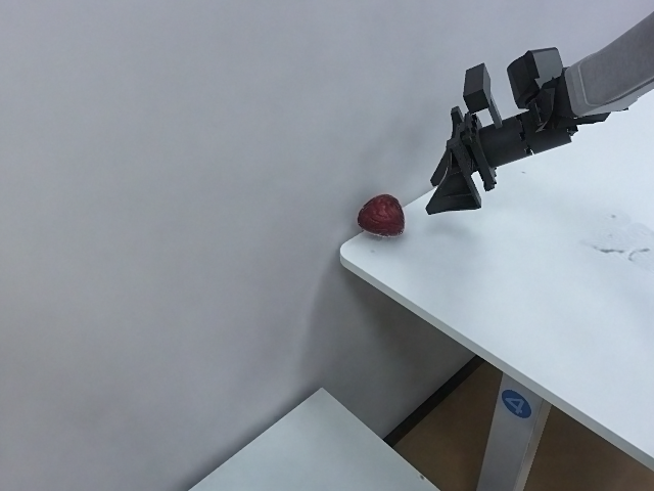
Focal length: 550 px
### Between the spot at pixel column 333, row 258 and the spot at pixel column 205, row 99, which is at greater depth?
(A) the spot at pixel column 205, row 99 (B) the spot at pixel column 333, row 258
B

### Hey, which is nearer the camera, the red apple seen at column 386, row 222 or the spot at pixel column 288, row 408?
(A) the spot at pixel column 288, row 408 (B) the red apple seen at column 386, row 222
B

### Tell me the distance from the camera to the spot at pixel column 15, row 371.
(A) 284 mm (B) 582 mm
B

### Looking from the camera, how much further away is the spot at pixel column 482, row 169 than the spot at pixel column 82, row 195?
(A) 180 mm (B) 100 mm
A

